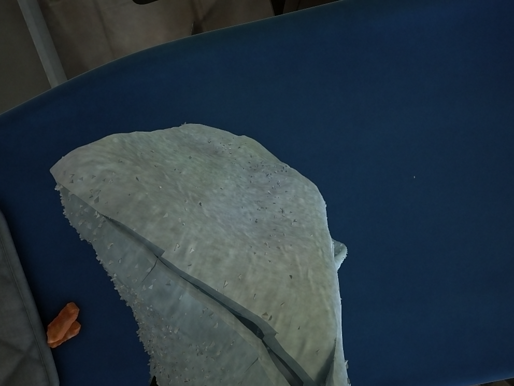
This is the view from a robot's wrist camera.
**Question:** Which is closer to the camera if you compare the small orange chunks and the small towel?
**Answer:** The small towel is closest.

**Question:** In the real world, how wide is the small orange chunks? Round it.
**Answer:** Somewhere near 2 cm.

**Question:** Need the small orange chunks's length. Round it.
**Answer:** Looks like 4 cm.

